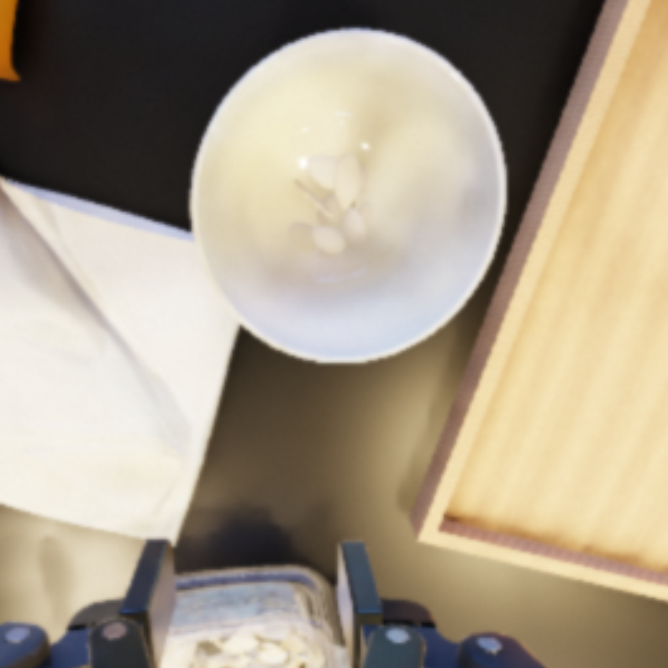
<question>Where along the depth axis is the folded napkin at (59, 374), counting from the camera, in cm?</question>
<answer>31.9 cm</answer>
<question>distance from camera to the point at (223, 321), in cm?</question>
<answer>32.4 cm</answer>
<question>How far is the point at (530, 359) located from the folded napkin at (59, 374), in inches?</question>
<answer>9.3 in</answer>
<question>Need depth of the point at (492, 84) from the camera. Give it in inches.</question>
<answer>12.6 in</answer>
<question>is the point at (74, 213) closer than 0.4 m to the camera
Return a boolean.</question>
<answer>true</answer>
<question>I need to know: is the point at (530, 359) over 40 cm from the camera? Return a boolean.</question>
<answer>false</answer>
